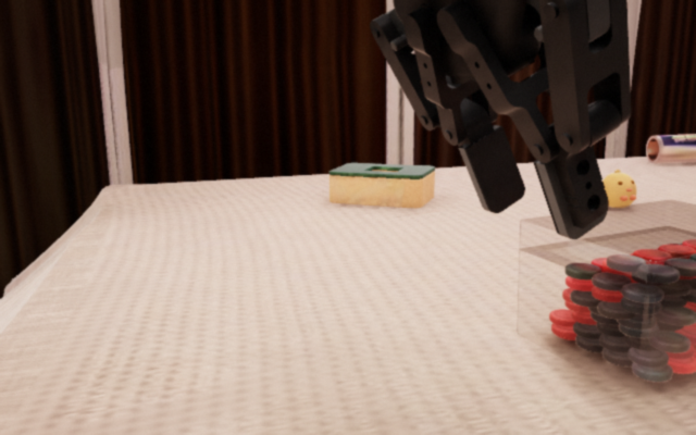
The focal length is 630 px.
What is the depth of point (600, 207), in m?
0.250
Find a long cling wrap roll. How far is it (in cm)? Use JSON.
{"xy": [684, 146], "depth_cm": 88.4}
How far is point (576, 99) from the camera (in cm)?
20.5
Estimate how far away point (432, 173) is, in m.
0.694
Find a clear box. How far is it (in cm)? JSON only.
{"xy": [549, 295], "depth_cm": 32.1}
